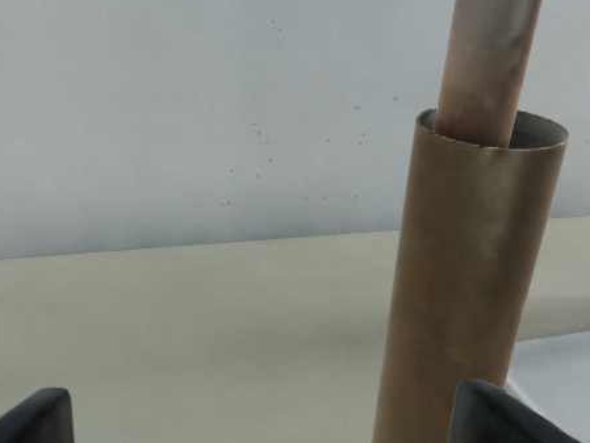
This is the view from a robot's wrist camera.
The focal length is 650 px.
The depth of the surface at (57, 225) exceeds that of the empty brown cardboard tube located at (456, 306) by 419 millimetres.
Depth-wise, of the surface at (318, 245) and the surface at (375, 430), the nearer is the surface at (375, 430).
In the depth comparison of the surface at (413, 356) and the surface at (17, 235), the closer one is the surface at (413, 356).
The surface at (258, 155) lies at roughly 670 millimetres from the camera.
